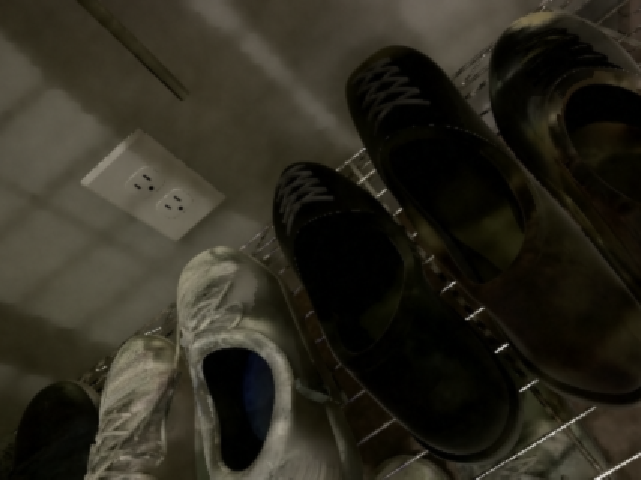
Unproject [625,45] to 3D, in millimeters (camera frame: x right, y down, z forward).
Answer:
(337, -215, 502)

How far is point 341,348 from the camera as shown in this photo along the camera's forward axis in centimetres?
26.6

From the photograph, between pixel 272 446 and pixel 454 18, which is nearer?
pixel 272 446

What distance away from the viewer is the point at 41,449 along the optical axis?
0.424m

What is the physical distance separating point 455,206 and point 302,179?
0.413 feet

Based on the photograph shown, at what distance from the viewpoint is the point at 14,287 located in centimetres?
45.2

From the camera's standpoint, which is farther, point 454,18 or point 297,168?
point 454,18

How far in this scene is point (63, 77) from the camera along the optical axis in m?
0.349

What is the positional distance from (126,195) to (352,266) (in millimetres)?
228

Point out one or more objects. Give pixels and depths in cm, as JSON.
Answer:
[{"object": "white shoes", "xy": [266, 402], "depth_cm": 35.8}, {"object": "black shoes", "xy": [490, 189], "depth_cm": 33.1}, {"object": "dark trainer", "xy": [365, 335], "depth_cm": 33.8}]

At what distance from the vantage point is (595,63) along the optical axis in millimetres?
270

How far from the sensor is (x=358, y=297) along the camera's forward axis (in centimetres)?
35.8

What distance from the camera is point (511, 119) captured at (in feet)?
1.098

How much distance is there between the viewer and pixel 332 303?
14.59 inches

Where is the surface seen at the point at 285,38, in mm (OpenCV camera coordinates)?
(-31, -180, 402)

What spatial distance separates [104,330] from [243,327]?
0.957 ft

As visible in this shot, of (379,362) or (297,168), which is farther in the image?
(297,168)

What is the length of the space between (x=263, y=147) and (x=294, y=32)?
11.6cm
